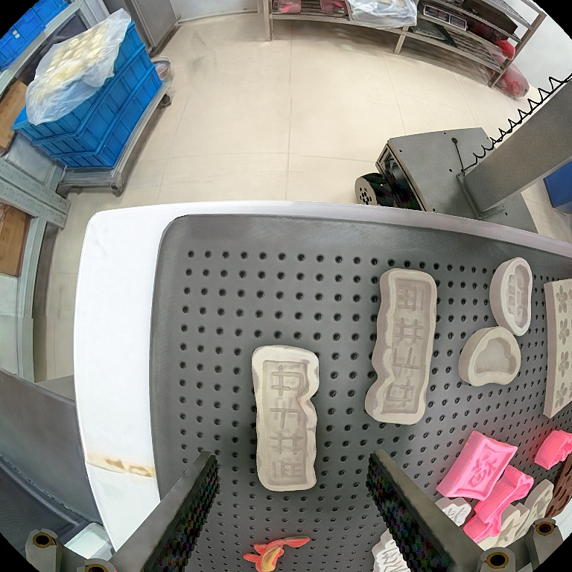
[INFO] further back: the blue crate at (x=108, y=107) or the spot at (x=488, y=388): the blue crate at (x=108, y=107)
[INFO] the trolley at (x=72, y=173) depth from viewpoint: 97.9 centimetres
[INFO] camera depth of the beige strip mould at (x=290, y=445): 15.0 centimetres
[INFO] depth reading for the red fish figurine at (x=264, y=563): 12.9 centimetres
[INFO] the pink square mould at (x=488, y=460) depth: 14.0 centimetres
